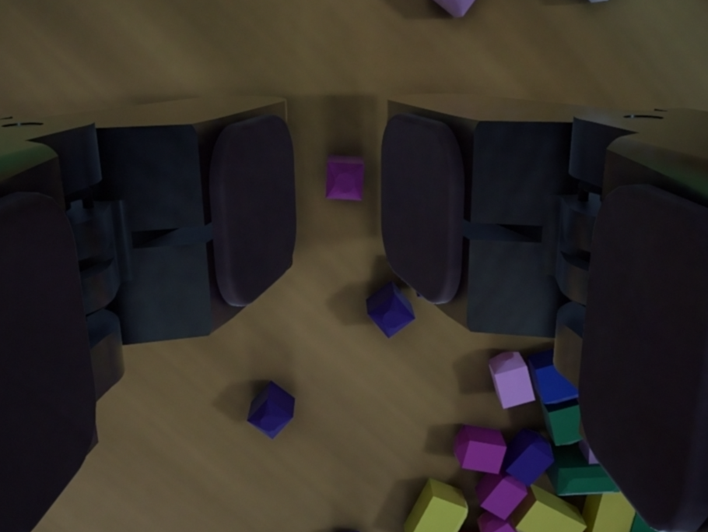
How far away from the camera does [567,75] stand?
0.16 metres

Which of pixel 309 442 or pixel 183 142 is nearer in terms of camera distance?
pixel 183 142

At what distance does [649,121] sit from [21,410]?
7.6cm

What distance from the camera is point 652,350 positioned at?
0.06 meters

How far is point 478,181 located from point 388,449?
10.4 centimetres

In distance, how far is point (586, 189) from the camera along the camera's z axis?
0.321 ft

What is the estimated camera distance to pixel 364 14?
0.15 m

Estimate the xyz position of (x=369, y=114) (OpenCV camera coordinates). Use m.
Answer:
(0.003, -0.034, 0.162)

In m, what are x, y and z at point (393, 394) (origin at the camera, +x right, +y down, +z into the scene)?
(0.010, 0.033, 0.184)

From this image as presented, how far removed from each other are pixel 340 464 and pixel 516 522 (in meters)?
0.05

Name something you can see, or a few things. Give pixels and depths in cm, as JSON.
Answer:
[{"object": "loose yellow brick", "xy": [527, 519], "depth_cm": 18.6}, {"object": "dark blue brick", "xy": [531, 458], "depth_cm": 18.0}, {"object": "loose pink brick", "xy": [510, 390], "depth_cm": 17.4}]

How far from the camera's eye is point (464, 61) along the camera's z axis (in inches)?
6.26

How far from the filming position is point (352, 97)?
0.16 m

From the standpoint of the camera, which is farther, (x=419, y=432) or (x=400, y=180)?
(x=419, y=432)

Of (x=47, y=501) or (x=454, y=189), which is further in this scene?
(x=454, y=189)

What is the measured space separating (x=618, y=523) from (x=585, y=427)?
0.420 ft

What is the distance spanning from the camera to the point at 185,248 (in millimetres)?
107

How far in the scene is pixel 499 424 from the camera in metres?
0.19
